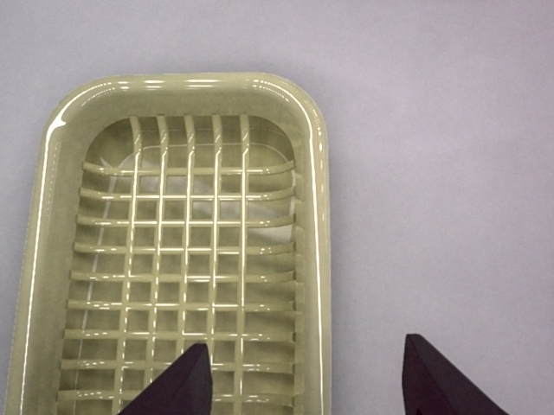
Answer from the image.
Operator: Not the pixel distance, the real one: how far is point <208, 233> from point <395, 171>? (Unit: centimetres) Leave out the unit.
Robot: 6.7
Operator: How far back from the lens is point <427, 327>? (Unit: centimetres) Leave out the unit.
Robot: 16.6
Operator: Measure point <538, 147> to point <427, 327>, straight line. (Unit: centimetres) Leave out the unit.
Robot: 7.2
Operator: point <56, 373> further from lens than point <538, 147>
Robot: No.
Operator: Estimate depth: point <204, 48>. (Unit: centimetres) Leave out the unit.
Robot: 19.6
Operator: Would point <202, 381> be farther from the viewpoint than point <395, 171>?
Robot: No.
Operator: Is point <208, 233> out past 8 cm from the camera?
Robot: Yes.
